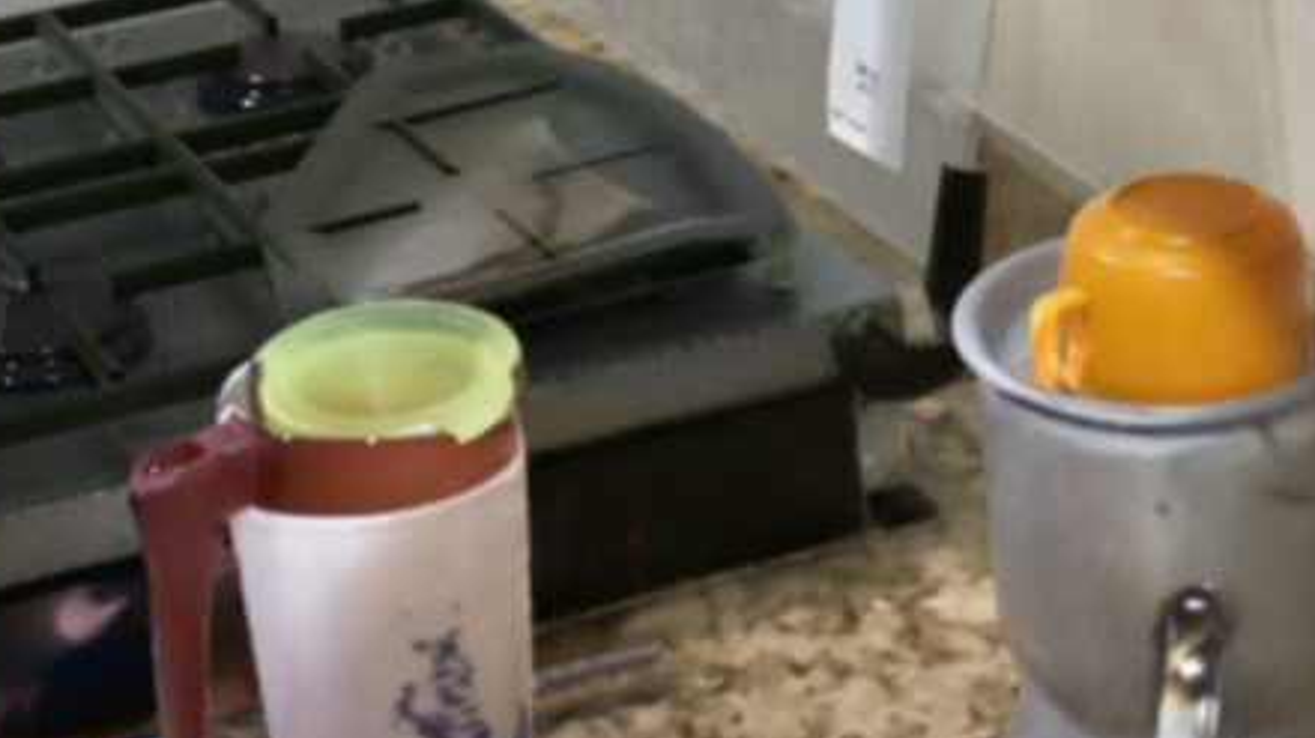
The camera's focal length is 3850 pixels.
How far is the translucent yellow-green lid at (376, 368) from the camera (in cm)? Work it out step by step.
True size ~ 9.0 cm
Opposite edges: (248, 366), (525, 372)
Size in pixels = sqrt((525 - 248)**2 + (372 - 366)**2) = 277 px
Depth = focal length * true size / size in pixels = 3850 * 9.0 / 277 = 125.1 cm
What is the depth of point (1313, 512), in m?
1.225
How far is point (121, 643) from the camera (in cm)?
138.7
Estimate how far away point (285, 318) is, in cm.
151.3
